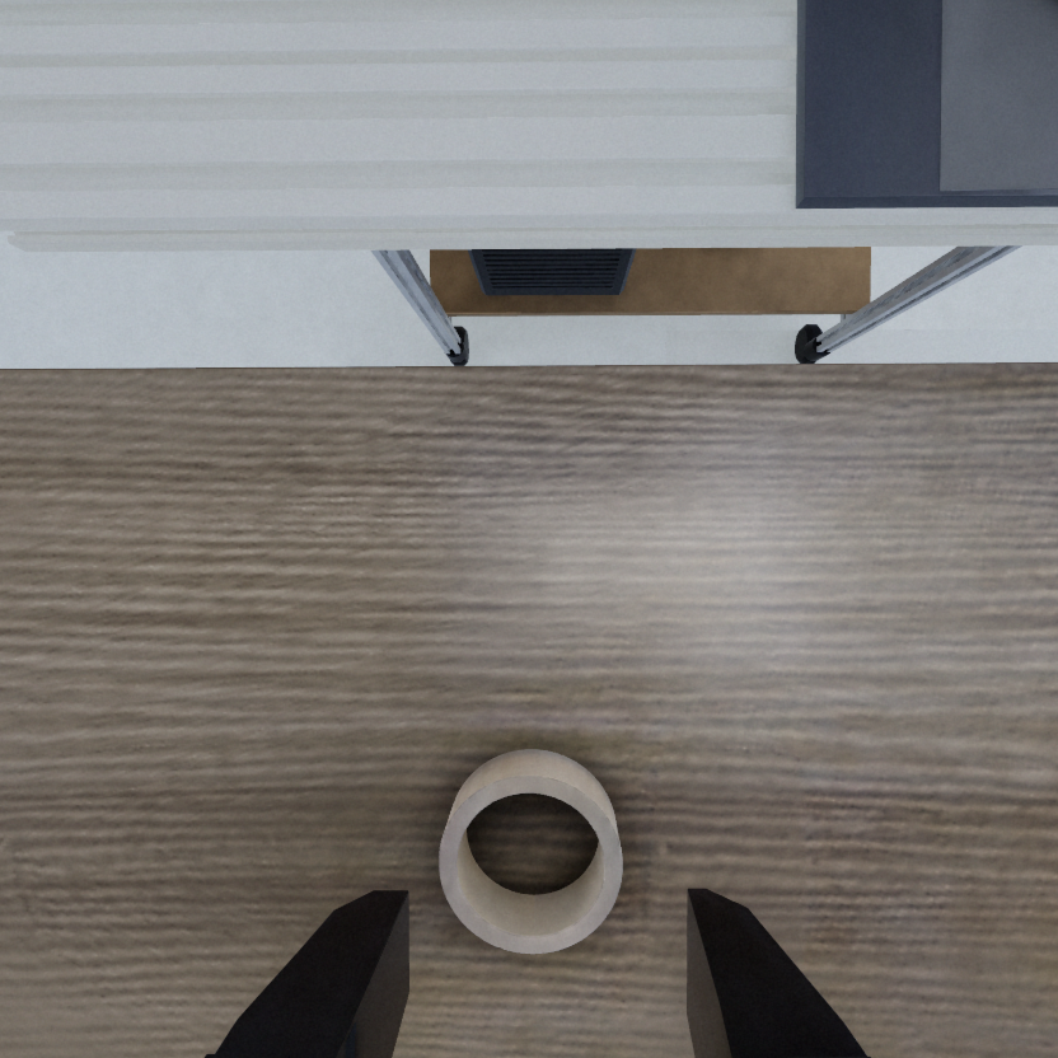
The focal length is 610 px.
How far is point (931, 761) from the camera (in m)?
0.152
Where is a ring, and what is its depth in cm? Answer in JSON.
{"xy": [486, 907], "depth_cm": 14.3}
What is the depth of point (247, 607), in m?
0.153
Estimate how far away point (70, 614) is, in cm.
15.4
